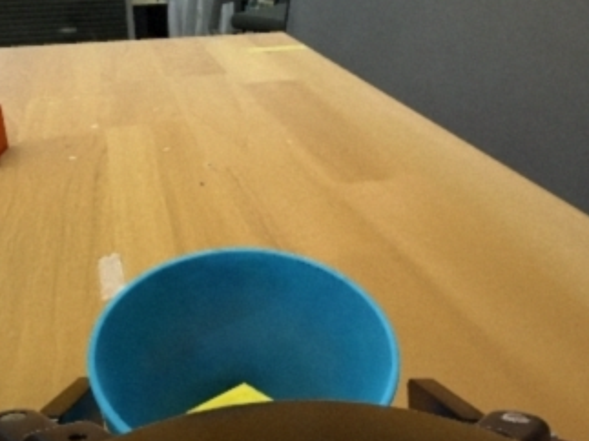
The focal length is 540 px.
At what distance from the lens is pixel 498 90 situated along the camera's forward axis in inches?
28.35

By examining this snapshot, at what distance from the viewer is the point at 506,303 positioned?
0.295 meters

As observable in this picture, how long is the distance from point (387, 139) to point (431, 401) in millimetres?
363

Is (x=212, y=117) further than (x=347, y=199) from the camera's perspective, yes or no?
Yes

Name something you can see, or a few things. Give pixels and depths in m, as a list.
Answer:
- office chair [276, 17]: 1.912 m

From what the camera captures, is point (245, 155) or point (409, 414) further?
point (245, 155)

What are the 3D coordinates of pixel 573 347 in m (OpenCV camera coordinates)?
(0.127, 0.057, 0.270)

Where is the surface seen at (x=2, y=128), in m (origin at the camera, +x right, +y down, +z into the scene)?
(-0.243, -0.076, 0.417)

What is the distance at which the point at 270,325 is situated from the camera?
18.2 centimetres

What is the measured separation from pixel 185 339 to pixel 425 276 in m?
0.172

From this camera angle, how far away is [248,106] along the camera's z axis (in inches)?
21.45

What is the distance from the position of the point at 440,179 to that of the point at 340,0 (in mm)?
829

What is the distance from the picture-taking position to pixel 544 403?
24.0 cm

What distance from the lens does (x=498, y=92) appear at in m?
0.721

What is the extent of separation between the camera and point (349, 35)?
109.9 cm

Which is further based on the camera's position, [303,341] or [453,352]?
[453,352]

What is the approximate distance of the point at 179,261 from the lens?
0.542 ft
